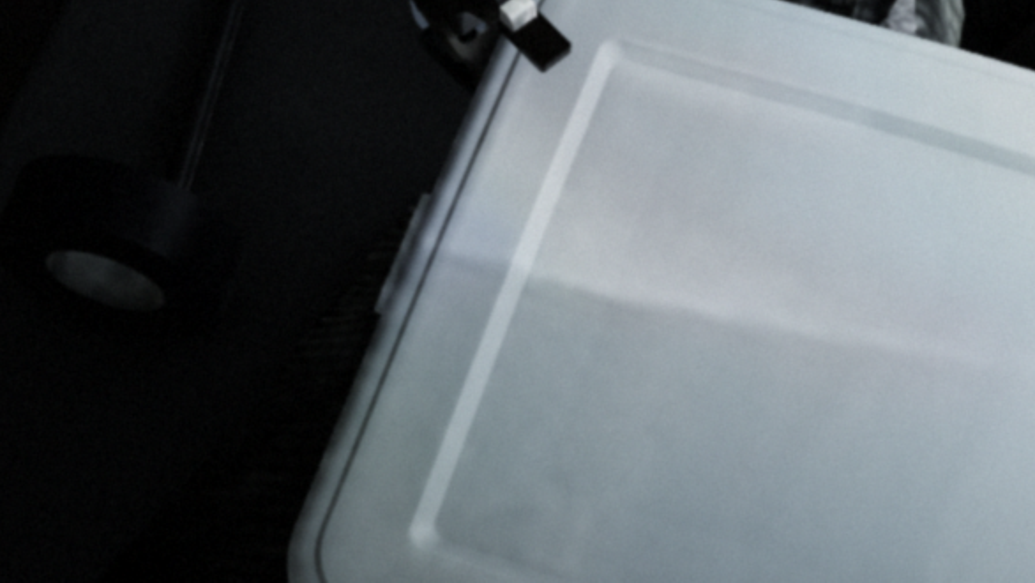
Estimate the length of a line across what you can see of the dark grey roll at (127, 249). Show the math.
Actual size ≈ 15.1 cm
Edges: (5, 202), (231, 289)
Apparent size = √((231 − 5)² + (289 − 202)²) = 242 px
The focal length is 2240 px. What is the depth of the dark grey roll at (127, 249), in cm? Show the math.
Distance from the camera = focal length × actual size / apparent size = 2240 × 15.1 / 242 = 139.8 cm
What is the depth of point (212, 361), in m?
1.507
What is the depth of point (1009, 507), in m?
1.122
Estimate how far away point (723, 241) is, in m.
1.186
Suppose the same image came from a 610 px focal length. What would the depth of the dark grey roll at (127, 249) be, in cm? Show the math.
Distance from the camera = focal length × actual size / apparent size = 610 × 15.1 / 242 = 38.1 cm
